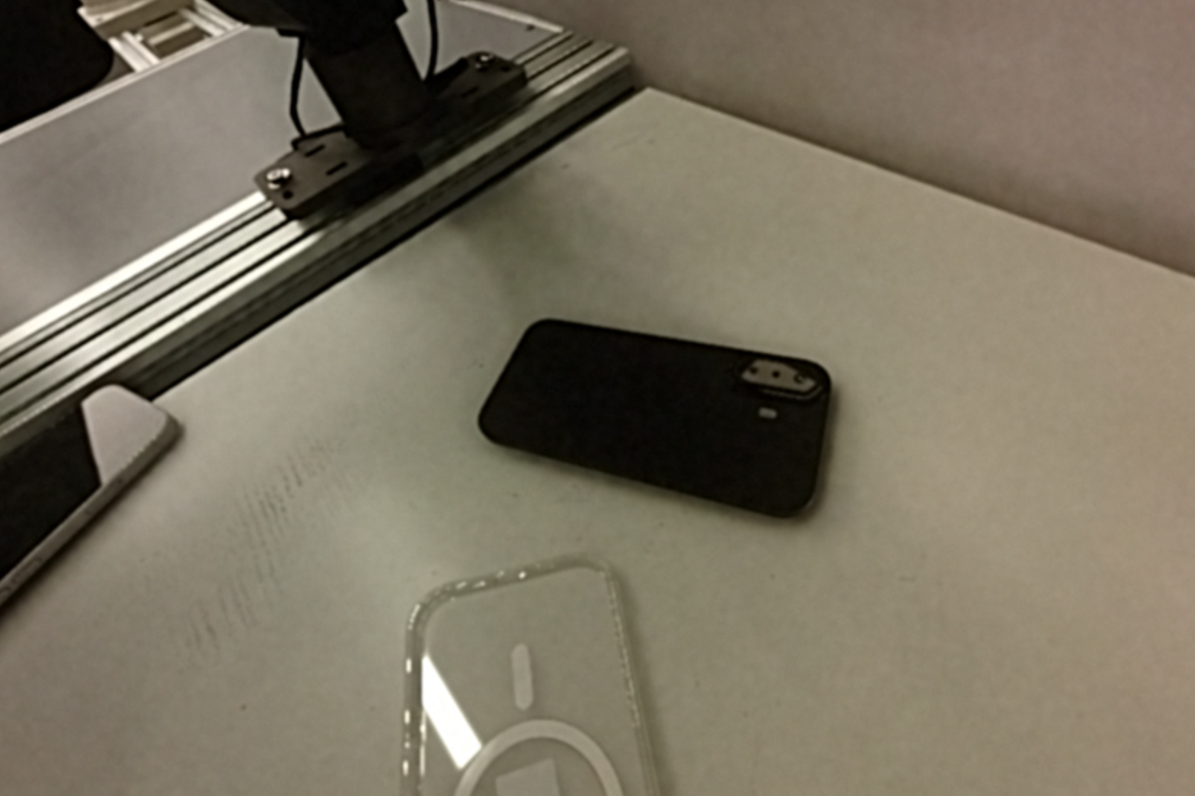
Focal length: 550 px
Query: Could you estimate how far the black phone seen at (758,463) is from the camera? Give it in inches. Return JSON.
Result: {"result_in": 8.3}
